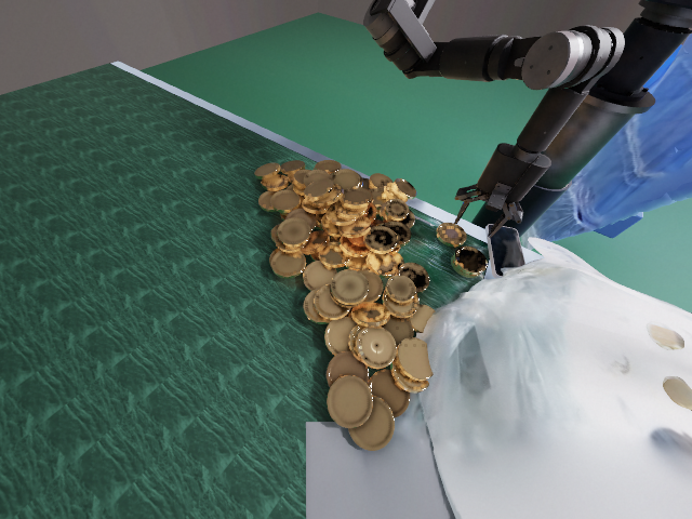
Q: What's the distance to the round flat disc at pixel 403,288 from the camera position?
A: 52.0 cm
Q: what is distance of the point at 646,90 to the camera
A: 58.3 cm
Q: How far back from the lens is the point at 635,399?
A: 37.6 cm
